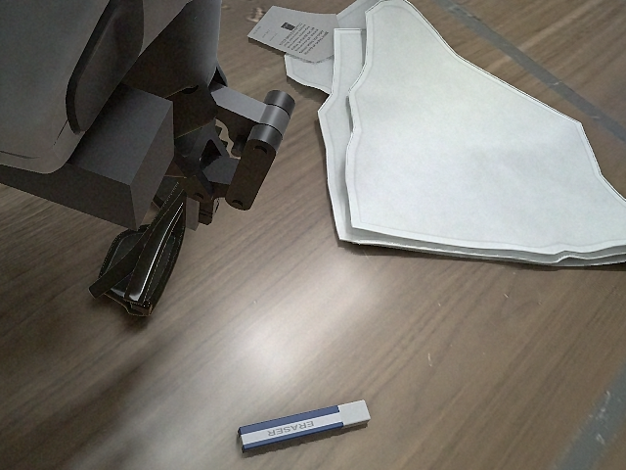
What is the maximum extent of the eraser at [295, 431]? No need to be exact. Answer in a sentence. The maximum extent of the eraser at [295, 431] is roughly 8cm.
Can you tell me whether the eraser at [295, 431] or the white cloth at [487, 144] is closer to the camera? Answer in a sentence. The nearer to the camera, of the eraser at [295, 431] and the white cloth at [487, 144], is the eraser.
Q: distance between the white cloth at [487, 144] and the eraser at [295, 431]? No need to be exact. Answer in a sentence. The segment joining the white cloth at [487, 144] and the eraser at [295, 431] has a length of 28cm.
